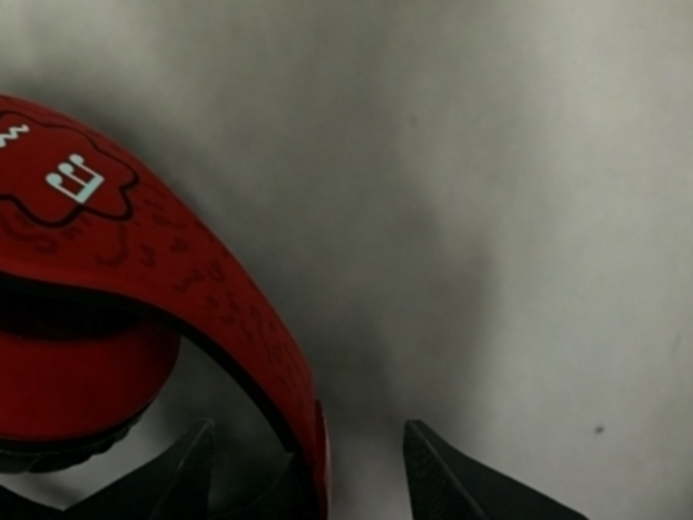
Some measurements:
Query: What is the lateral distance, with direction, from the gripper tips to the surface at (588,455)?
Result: 12 centimeters right
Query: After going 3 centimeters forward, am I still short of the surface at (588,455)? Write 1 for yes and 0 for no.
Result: 0
